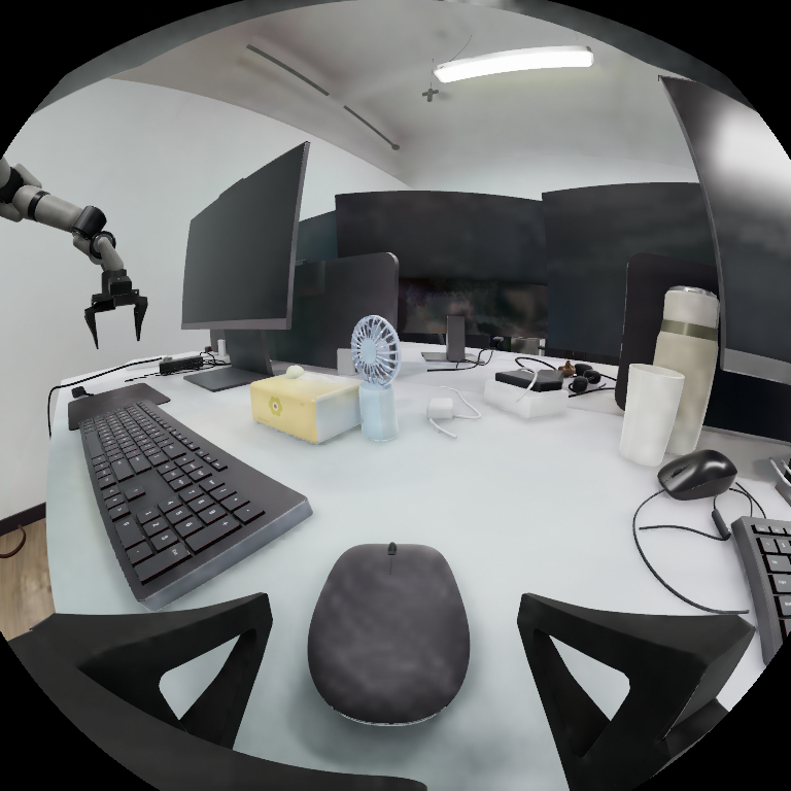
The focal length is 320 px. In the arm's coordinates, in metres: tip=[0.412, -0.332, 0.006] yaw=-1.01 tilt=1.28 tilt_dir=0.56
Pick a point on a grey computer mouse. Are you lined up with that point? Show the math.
Grey computer mouse: at (406, 598)
Where the gripper would land if it went straight down: (394, 630)
Gap right in the picture: about 0.004 m
Gap up in the picture: about 0.016 m
Picture right, in the arm's axes = (cos(yaw), sin(yaw)) = (cos(-1.01), sin(-1.01)) = (0.532, -0.847)
Picture up, in the arm's axes = (-sin(yaw), cos(yaw)) = (0.847, 0.532)
Move = gap right * picture right + gap up * picture up = 0.004 * (0.532, -0.847) + 0.016 * (0.847, 0.532) = (0.016, 0.005) m
Target = tip + move = (0.412, -0.332) + (0.016, 0.005) = (0.428, -0.327) m
Length of the move = sqrt(0.016^2 + 0.005^2) = 0.017 m
Lined up (within 0.02 m)? 0.017 < 0.02, so yes
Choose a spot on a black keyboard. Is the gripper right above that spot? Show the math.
Black keyboard: at (166, 502)
Where the gripper would land if it went straight down: (394, 630)
Gap right in the picture: about -0.169 m
Gap up in the picture: about 0.087 m
Picture right, in the arm's axes = (cos(yaw), sin(yaw)) = (cos(-1.01), sin(-1.01)) = (0.532, -0.847)
Picture up, in the arm's axes = (-sin(yaw), cos(yaw)) = (0.847, 0.532)
Move = gap right * picture right + gap up * picture up = -0.169 * (0.532, -0.847) + 0.087 * (0.847, 0.532) = (-0.016, 0.189) m
Target = tip + move = (0.412, -0.332) + (-0.016, 0.189) = (0.396, -0.143) m
Length of the move = sqrt((-0.016)^2 + 0.189^2) = 0.190 m
Lined up (within 0.02 m)? 0.190 >= 0.02, so no
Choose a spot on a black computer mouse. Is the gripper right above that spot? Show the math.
Black computer mouse: at (693, 472)
Where the gripper would land if it went straight down: (394, 630)
Gap right in the picture: about 0.273 m
Gap up in the picture: about 0.101 m
Picture right, in the arm's axes = (cos(yaw), sin(yaw)) = (cos(-1.01), sin(-1.01)) = (0.532, -0.847)
Picture up, in the arm's axes = (-sin(yaw), cos(yaw)) = (0.847, 0.532)
Move = gap right * picture right + gap up * picture up = 0.273 * (0.532, -0.847) + 0.101 * (0.847, 0.532) = (0.231, -0.177) m
Target = tip + move = (0.412, -0.332) + (0.231, -0.177) = (0.643, -0.509) m
Length of the move = sqrt(0.231^2 + (-0.177)^2) = 0.291 m
Lined up (within 0.02 m)? 0.291 >= 0.02, so no
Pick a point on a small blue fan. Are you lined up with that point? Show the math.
Small blue fan: at (370, 399)
Where the gripper would land if it went straight down: (394, 630)
Gap right in the picture: about -0.027 m
Gap up in the picture: about 0.252 m
Picture right, in the arm's axes = (cos(yaw), sin(yaw)) = (cos(-1.01), sin(-1.01)) = (0.532, -0.847)
Picture up, in the arm's axes = (-sin(yaw), cos(yaw)) = (0.847, 0.532)
Move = gap right * picture right + gap up * picture up = -0.027 * (0.532, -0.847) + 0.252 * (0.847, 0.532) = (0.199, 0.157) m
Target = tip + move = (0.412, -0.332) + (0.199, 0.157) = (0.611, -0.175) m
Length of the move = sqrt(0.199^2 + 0.157^2) = 0.253 m
Lined up (within 0.02 m)? 0.253 >= 0.02, so no
